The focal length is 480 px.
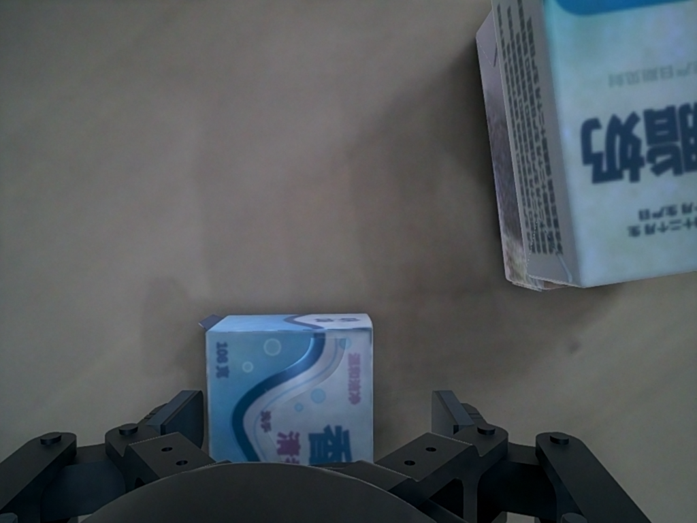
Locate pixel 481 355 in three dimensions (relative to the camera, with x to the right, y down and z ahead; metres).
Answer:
(0.058, 0.041, 0.209)

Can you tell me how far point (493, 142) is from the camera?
197mm

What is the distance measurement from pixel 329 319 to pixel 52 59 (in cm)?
15.8

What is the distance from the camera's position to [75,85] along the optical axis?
0.201 meters

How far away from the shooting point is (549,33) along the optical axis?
0.415 feet

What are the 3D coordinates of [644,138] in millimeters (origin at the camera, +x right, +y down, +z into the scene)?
(78, -32, 127)

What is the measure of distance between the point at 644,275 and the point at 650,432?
0.121m

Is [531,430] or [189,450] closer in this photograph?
[189,450]

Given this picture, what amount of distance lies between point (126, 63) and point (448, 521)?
20.5 centimetres

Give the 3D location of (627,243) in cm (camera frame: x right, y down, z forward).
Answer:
(7.5, -0.5, 12.9)

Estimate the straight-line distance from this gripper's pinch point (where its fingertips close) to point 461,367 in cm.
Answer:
6.6

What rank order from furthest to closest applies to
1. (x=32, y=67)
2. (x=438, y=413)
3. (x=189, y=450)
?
(x=32, y=67)
(x=438, y=413)
(x=189, y=450)

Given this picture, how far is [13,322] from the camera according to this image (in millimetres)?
206

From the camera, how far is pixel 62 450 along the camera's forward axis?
12.3cm

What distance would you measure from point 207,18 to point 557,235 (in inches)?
6.45

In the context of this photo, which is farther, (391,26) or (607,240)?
(391,26)

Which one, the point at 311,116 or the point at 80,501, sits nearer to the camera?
the point at 80,501

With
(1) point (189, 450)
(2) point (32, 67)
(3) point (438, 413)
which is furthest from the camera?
(2) point (32, 67)

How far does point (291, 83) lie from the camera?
203 mm

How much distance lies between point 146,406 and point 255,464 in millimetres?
170

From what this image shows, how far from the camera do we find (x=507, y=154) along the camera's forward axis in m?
0.183

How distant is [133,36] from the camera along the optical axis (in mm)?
201

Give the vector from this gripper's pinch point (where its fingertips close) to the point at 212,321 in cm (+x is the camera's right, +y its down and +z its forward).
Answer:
(-4.2, -3.4, 0.3)

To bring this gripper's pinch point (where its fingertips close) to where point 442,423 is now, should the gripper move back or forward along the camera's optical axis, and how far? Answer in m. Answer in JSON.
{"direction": "back", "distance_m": 0.026}

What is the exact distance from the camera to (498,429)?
0.137 m

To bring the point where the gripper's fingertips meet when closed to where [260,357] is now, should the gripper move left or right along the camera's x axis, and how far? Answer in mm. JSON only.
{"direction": "left", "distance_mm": 20}
